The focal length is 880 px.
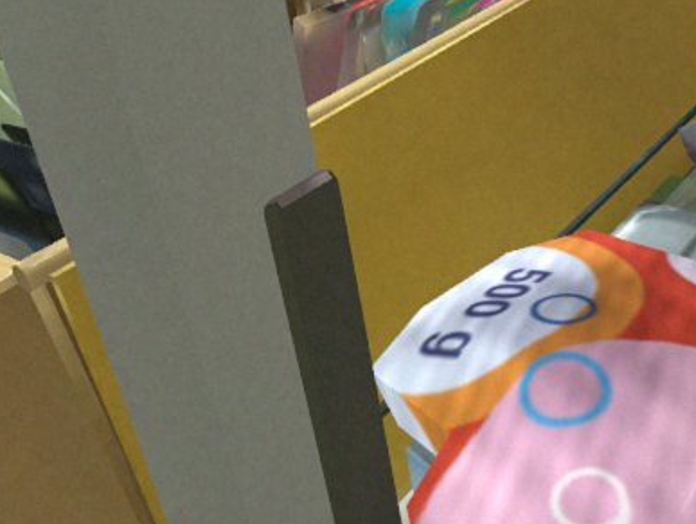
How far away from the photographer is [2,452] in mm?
327

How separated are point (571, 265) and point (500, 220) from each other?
140mm

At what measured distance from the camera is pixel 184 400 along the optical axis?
0.483 feet

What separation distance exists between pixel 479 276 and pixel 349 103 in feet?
0.29

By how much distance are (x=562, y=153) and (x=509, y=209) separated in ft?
0.14

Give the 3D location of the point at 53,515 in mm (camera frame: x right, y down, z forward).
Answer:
(-103, 89, 328)

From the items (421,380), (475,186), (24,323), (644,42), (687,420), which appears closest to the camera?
(687,420)

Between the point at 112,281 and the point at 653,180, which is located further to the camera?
the point at 653,180

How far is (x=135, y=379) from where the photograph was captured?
15.5cm

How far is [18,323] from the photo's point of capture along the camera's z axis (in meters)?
0.24

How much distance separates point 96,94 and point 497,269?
122 millimetres

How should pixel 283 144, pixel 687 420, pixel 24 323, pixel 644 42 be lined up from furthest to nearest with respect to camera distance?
1. pixel 644 42
2. pixel 24 323
3. pixel 687 420
4. pixel 283 144

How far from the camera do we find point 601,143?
0.40 metres

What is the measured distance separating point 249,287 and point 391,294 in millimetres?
167

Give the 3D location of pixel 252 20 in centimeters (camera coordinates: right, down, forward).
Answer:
(-1.4, -3.5, 13.0)

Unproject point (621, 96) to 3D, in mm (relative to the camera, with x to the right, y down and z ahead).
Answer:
(130, -79, 407)

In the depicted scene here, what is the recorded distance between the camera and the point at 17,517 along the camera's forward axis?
365 millimetres

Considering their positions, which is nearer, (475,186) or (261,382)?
(261,382)

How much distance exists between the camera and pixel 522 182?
0.36 metres

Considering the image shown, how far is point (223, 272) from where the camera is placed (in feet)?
0.45

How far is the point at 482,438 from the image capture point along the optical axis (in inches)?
6.60

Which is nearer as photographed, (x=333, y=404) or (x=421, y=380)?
(x=333, y=404)

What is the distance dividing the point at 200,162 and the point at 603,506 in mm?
87
